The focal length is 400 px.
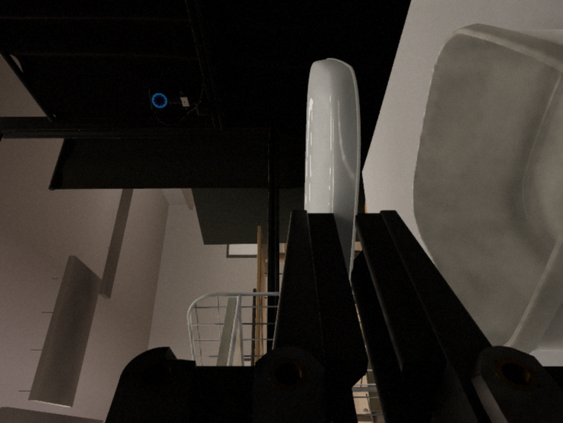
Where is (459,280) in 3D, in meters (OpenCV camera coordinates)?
(0.086, 0.034, 0.195)

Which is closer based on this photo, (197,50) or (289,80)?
(197,50)

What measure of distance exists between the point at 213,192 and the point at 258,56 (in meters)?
0.885

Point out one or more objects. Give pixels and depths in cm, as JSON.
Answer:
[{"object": "white snap-on lid", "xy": [333, 180], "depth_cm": 11.4}]

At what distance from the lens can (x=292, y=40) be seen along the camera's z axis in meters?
1.324

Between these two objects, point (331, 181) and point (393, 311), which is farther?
point (331, 181)

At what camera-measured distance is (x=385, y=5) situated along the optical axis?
121.5cm

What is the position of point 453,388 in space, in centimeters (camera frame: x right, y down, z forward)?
(2.9, 3.0, 6.7)

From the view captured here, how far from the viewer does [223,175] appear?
161.5 centimetres

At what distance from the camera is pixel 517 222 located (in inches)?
9.09

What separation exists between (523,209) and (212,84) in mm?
1289

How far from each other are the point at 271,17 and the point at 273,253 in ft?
2.430

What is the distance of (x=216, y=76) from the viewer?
1.396 m

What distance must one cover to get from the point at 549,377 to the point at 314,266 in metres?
0.048

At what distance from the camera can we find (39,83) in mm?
1434

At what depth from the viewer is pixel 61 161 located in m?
1.640

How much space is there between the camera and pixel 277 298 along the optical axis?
4.114 ft

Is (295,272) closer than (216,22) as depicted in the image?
Yes
